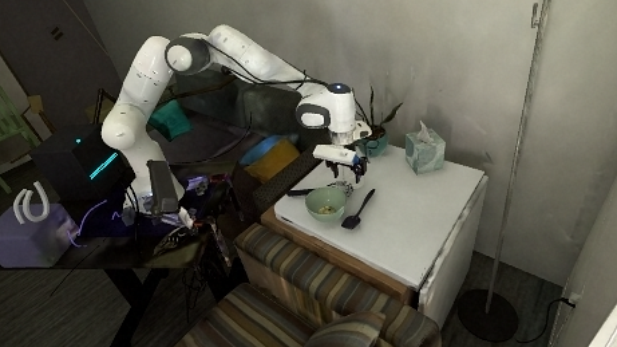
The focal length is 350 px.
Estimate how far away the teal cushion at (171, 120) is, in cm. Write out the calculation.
Real size ≈ 22.1 cm
Opposite edges: (156, 131), (184, 113)
Apparent size = sqrt((184 - 156)^2 + (131 - 113)^2) = 33 px
Depth = focal length * real size / apparent size = 350 * 22.1 / 33 = 234.4 cm
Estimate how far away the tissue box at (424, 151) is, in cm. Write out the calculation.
Real size ≈ 15.5 cm
Opposite edges: (405, 155), (444, 147)
Apparent size = sqrt((444 - 405)^2 + (155 - 147)^2) = 40 px
Depth = focal length * real size / apparent size = 350 * 15.5 / 40 = 135.6 cm
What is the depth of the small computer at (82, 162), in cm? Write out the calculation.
Real size ≈ 32.8 cm
Opposite edges: (58, 129), (105, 193)
Apparent size = sqrt((105 - 58)^2 + (193 - 129)^2) = 79 px
Depth = focal length * real size / apparent size = 350 * 32.8 / 79 = 145.3 cm
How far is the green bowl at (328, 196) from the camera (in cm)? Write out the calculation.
Real size ≈ 14.9 cm
Opposite edges: (305, 204), (346, 204)
Apparent size = 346 - 305 = 41 px
Depth = focal length * real size / apparent size = 350 * 14.9 / 41 = 127.2 cm
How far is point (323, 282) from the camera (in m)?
1.121
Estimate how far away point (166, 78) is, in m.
1.059
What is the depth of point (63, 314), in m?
1.909
